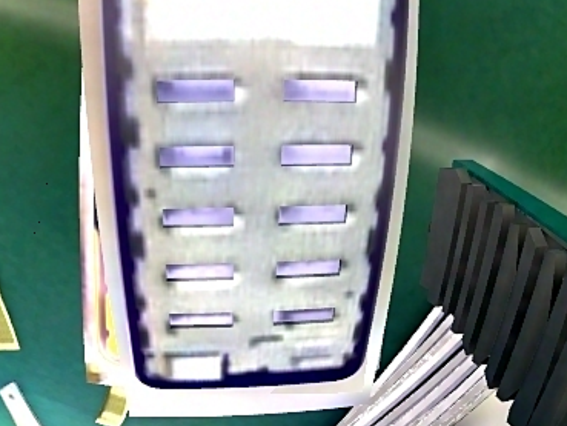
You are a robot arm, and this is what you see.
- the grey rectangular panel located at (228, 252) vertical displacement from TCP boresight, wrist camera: 2.8 cm down
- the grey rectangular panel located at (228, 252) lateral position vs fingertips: 0.7 cm to the right
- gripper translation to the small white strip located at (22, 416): 14.0 cm to the left / 23.6 cm down / 16.8 cm forward
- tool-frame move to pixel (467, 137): 14.2 cm to the right / 2.2 cm down / 15.4 cm forward
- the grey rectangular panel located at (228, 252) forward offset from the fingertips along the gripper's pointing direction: 4.5 cm
